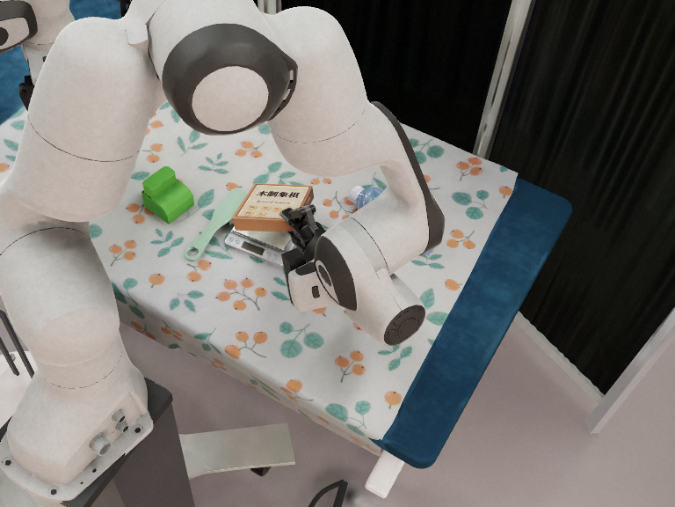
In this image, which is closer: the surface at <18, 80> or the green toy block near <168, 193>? The green toy block near <168, 193>.
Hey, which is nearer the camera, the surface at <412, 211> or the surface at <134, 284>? The surface at <412, 211>.
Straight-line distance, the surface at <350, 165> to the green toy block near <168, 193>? 0.59 metres.
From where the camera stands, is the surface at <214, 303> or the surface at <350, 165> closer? The surface at <350, 165>.
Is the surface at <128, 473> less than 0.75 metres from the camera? No.
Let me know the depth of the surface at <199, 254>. 1.32 metres.
